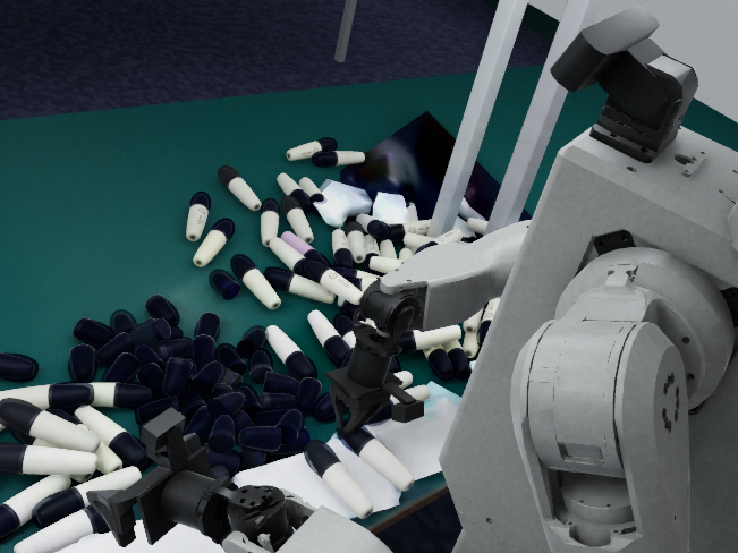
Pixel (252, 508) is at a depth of 87 cm.
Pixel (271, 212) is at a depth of 172 cm.
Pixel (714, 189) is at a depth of 70 cm.
